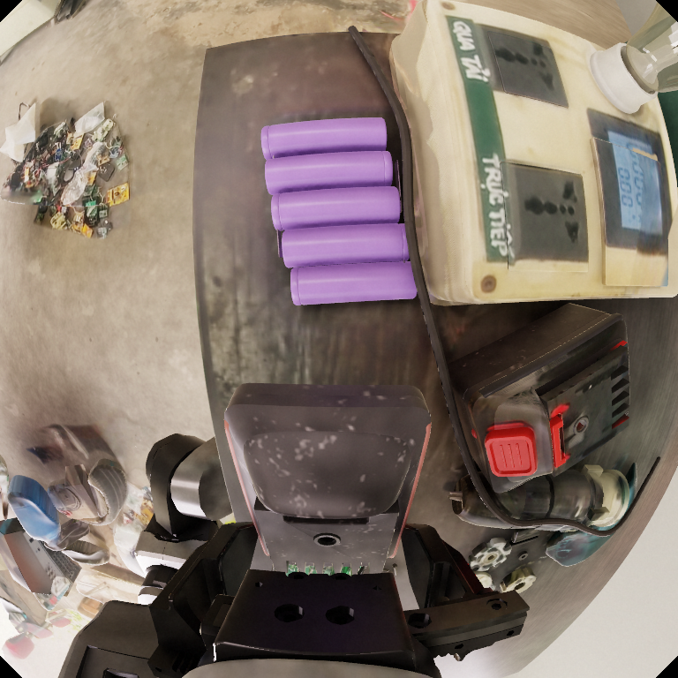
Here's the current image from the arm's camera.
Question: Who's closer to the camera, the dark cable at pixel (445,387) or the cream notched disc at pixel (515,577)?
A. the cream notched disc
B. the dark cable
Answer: B

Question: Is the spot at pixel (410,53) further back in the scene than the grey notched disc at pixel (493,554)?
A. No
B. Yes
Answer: A

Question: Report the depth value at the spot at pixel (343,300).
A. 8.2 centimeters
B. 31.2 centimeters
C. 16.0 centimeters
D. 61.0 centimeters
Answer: C

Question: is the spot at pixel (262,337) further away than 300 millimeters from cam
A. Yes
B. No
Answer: B

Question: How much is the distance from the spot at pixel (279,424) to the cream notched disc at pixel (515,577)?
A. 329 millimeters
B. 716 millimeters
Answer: A

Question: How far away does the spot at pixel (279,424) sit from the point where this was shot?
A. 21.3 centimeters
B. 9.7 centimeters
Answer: B

